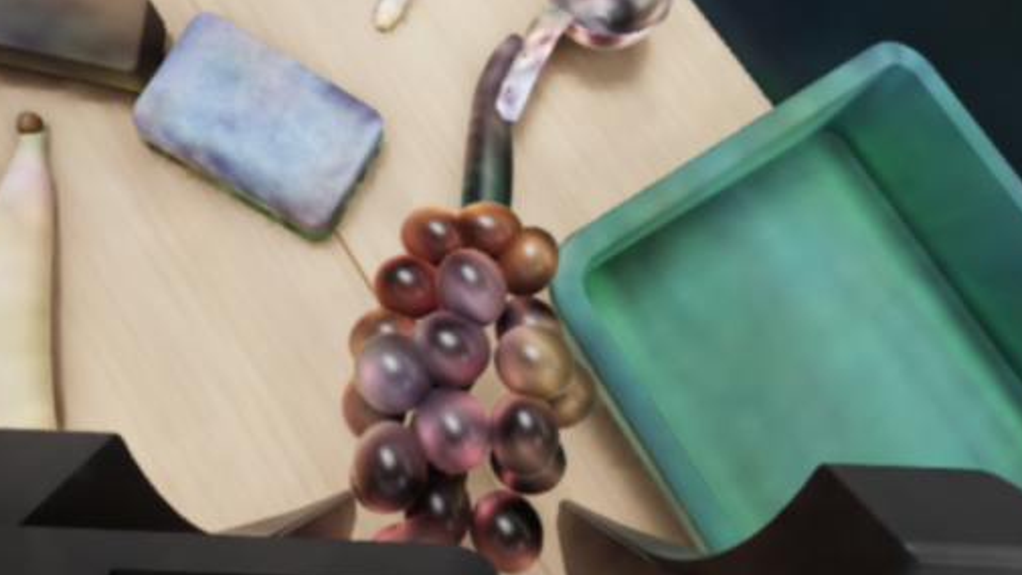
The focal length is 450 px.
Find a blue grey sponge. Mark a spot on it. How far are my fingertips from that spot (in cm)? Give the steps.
Where the fingertips would meet: pixel (453, 505), depth ~ 14.7 cm
Blue grey sponge: pixel (314, 175), depth ~ 23.2 cm
Forward = object depth - fingertip depth = 23.2 - 14.7 = 8.5 cm
Right of the fingertips ~ -7.3 cm
Down from the fingertips ~ -12.4 cm
Total distance = sqrt(forward**2 + right**2 + down**2) = sqrt(8.5**2 + (-7.3)**2 + (-12.4)**2) = 16.7 cm
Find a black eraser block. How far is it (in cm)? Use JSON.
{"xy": [108, 49], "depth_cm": 22.2}
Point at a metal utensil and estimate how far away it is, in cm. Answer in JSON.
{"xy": [383, 11], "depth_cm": 27.7}
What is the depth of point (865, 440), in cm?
27.0
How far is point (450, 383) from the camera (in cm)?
12.6
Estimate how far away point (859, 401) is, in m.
0.275
